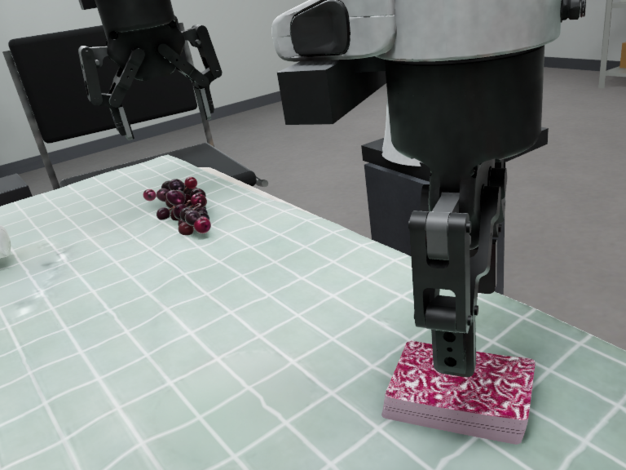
How far off is the spot at (257, 181) from whoever took this picture in m? 1.596
How far off is the spot at (26, 210) from whoever took this picture in m? 0.810
How far off is the spot at (310, 246) from whoever took this picture in m? 0.586
How far off is the spot at (228, 231) from whoever took this picture in m? 0.646
